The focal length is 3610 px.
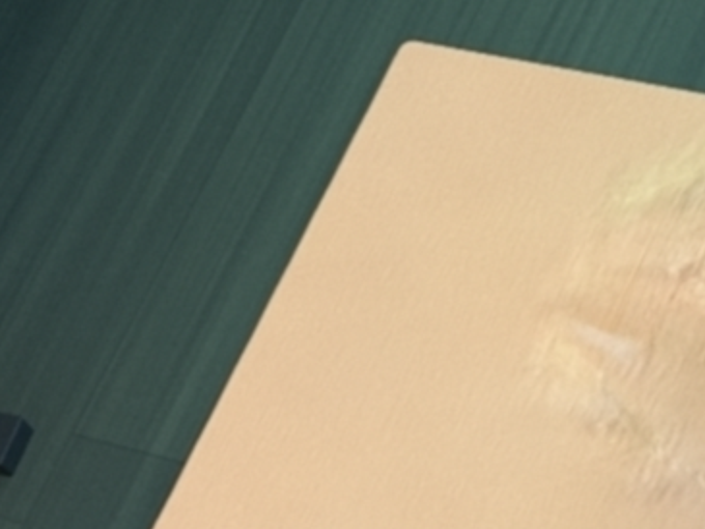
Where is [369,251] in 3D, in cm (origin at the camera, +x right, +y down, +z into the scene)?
(1.7, -1.2, 348.8)

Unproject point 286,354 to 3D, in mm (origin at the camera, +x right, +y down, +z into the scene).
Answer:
(-63, 86, 3463)

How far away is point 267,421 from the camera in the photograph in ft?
11.249

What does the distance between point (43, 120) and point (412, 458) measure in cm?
158.4

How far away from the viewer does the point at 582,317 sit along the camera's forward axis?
10.964 feet

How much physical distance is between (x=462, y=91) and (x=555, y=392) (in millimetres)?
381

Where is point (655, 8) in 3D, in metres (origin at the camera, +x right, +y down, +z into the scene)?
(0.376, -0.318, 4.479)

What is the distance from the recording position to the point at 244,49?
472.7cm

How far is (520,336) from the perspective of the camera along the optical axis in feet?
11.021

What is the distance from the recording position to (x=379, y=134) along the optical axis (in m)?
3.562

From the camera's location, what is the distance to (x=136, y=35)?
4819 millimetres

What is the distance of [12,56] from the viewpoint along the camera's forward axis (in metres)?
4.892

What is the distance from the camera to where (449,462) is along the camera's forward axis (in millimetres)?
3317

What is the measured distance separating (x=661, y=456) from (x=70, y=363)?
1.480 metres

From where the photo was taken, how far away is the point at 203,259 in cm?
456.4

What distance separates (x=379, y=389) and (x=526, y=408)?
0.158m
